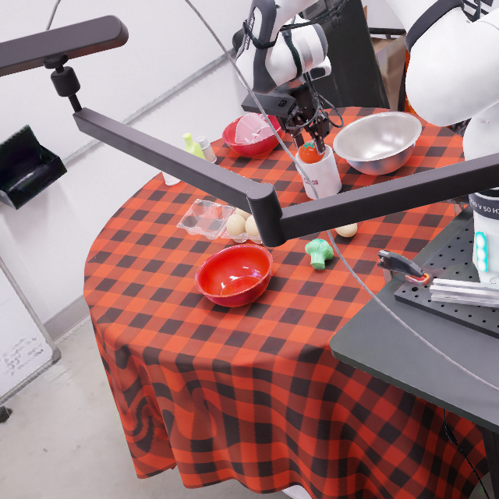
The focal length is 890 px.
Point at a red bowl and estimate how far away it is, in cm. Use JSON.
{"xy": [245, 272], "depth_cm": 185.3}
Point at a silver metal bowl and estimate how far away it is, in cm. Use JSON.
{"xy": [369, 138], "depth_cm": 208.2}
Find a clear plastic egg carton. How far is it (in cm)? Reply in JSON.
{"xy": [201, 221], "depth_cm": 203.2}
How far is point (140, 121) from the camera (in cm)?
310.0
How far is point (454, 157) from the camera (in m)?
1.97
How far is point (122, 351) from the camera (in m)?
1.81
